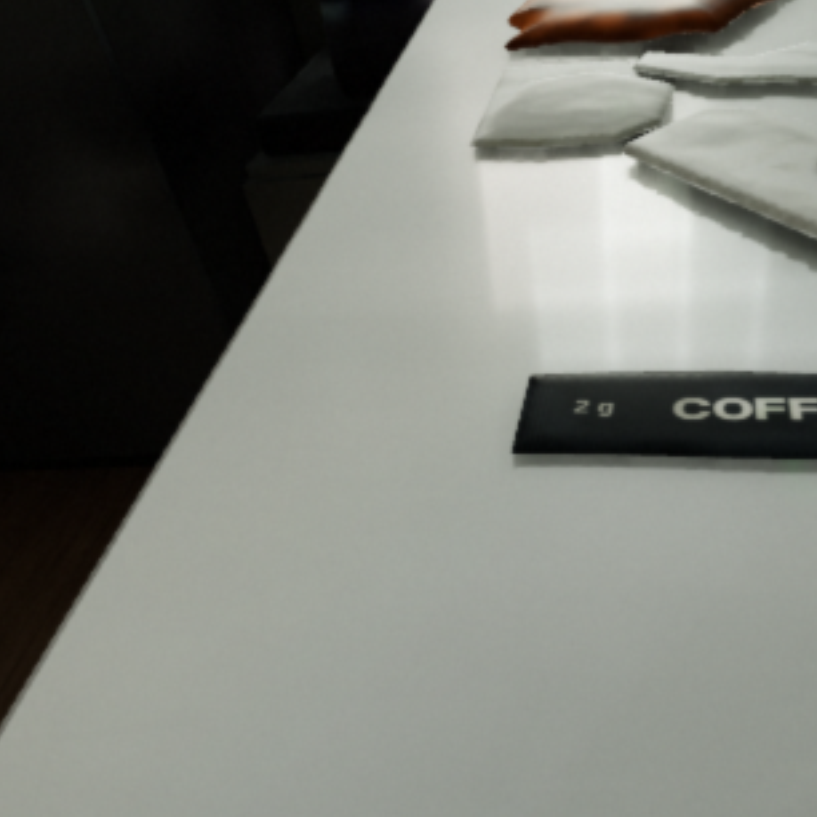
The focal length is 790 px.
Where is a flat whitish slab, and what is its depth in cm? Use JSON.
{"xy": [626, 113], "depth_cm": 35.0}
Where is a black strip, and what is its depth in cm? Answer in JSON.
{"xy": [551, 409], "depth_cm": 20.7}
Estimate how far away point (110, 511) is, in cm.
136.2
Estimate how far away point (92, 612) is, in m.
0.18
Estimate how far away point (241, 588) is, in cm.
17.8
